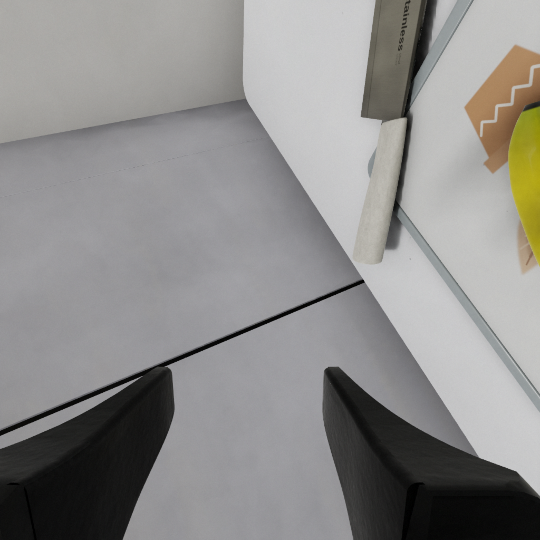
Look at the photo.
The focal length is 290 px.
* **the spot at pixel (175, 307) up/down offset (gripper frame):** down: 0.044 m
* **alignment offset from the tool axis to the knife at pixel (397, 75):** right: 0.100 m, then up: 0.166 m
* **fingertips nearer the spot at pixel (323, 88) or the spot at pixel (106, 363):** the spot at pixel (106, 363)
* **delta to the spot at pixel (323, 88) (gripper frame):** right: 0.066 m, then up: 0.197 m, then forward: 0.242 m
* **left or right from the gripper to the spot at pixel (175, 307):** left
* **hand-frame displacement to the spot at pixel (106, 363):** left: 0.166 m, then down: 0.090 m, then forward: 0.182 m
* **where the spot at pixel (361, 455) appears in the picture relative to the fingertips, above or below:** below
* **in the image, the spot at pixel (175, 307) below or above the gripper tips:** above
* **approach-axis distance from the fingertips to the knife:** 0.130 m
